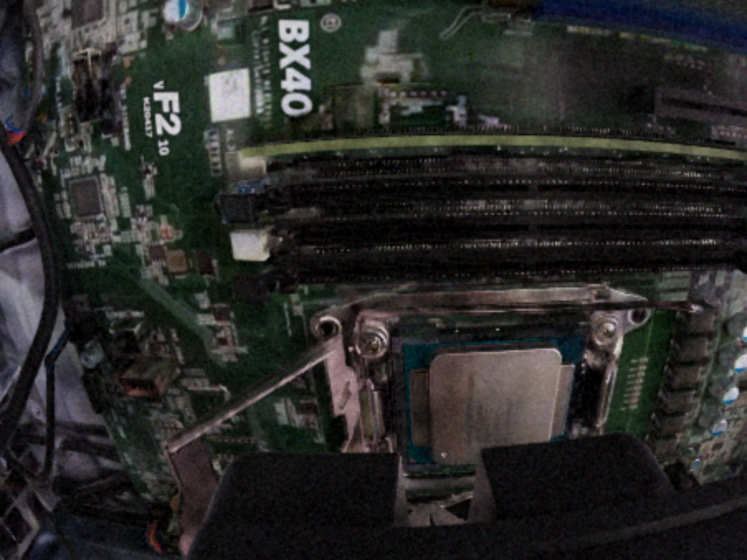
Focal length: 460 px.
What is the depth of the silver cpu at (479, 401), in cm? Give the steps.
Actual span ~ 5.1 cm
Endpoints: (406, 405), (571, 397)
Span in the image = sqrt((571 - 406)**2 + (405 - 397)**2) = 165 px
Distance = focal length * actual span / span in the image = 460 * 5.1 / 165 = 14.2 cm
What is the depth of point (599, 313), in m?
0.129
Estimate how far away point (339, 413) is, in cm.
12.6
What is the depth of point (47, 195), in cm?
11.1
